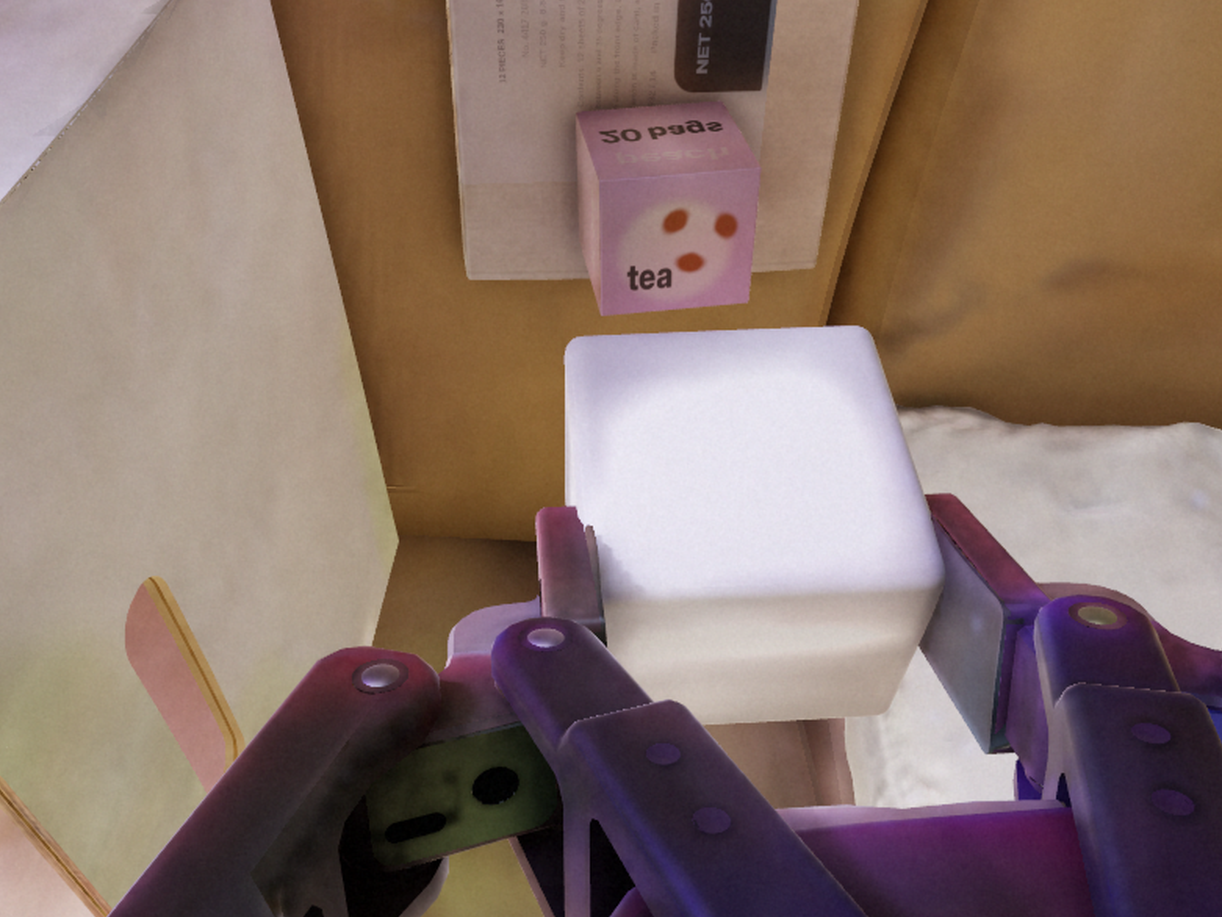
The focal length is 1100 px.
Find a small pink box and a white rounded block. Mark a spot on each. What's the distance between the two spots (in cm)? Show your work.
Small pink box: at (665, 208), depth ≈ 41.2 cm
White rounded block: at (748, 604), depth ≈ 15.2 cm
Difference in the image plane ≈ 10.7 cm
Depth difference = 41.2 - 15.2 = 26.0 cm
Straight-line distance = √(difference in the image plane² + depth difference²) = √(10.7² + 26.0²) = 28.1 cm
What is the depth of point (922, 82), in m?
0.496
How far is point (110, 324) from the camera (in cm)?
27.9
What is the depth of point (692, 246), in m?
0.424
